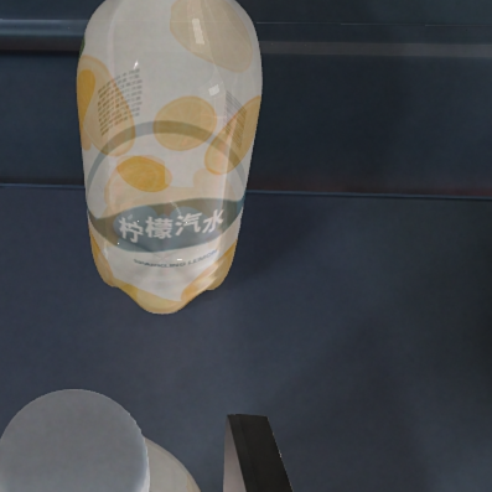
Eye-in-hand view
finger-to-lemon drink bottle at (x=188, y=74) gap: 16.3 cm
the surface at (x=386, y=376) L/R of the jaws: right
fingertips to the surface at (x=397, y=395): 27.4 cm
the surface at (x=480, y=264) along-axis offset from fingertips: 27.3 cm
tool tip to the surface at (x=386, y=376) along axis: 23.1 cm
lateral gap from the fingertips to the surface at (x=480, y=264): 18.1 cm right
